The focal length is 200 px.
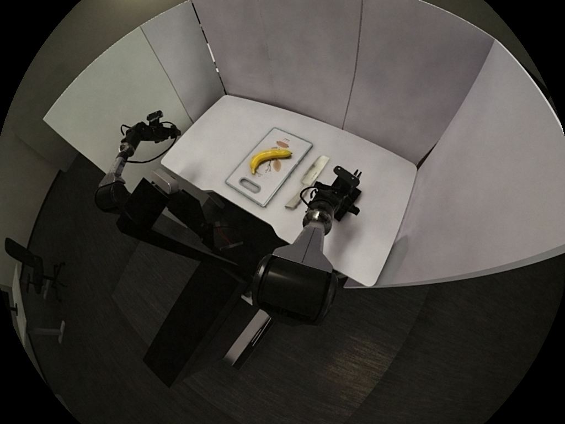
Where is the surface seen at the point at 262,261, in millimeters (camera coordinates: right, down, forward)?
(-24, 59, 236)

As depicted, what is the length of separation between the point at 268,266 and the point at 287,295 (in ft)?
0.136

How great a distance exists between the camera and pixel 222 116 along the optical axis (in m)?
1.017

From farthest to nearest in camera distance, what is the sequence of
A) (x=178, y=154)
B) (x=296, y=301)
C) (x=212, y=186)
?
(x=178, y=154) > (x=212, y=186) > (x=296, y=301)

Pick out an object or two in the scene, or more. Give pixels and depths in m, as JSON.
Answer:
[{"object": "white cutting board", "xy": [265, 176], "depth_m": 0.816}, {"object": "yellow banana", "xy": [285, 152], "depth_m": 0.810}, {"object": "knife", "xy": [316, 166], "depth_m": 0.815}]

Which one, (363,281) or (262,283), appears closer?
(262,283)

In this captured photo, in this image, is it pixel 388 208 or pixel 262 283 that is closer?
pixel 262 283

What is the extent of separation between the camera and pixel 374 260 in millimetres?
652

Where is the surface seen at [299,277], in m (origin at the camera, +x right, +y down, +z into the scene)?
(0.019, 0.075, 0.220)

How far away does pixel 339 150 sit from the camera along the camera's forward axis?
83.7 cm

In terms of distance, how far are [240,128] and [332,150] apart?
479mm

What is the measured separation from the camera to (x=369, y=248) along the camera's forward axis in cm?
67.0

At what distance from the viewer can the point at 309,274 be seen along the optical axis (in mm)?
226

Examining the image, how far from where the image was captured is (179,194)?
29.44 inches

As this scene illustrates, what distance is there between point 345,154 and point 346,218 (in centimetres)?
29.9

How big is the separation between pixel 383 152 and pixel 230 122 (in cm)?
79.0

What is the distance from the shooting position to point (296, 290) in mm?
213

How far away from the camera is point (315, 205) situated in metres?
0.389
